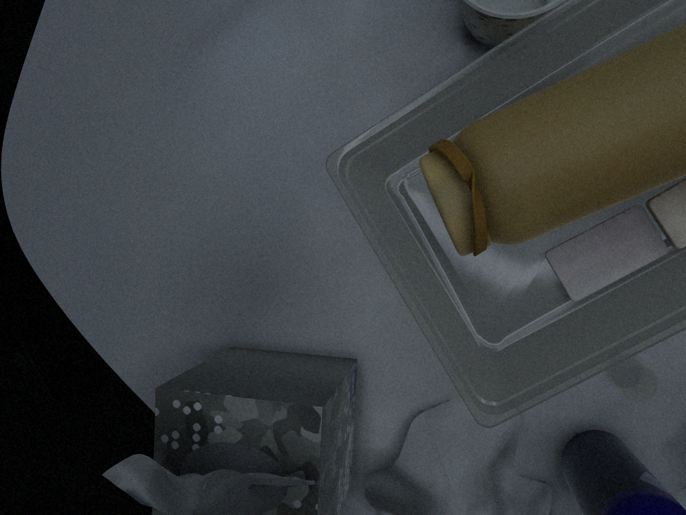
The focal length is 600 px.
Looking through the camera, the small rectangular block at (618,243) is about 44 cm away.
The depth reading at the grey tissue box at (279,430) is 37 cm.
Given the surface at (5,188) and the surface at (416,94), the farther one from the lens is the surface at (5,188).
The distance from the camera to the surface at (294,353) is 49 cm.
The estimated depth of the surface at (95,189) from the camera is 52 cm.
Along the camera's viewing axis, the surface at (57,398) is 128 cm out.
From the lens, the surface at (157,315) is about 52 cm away.
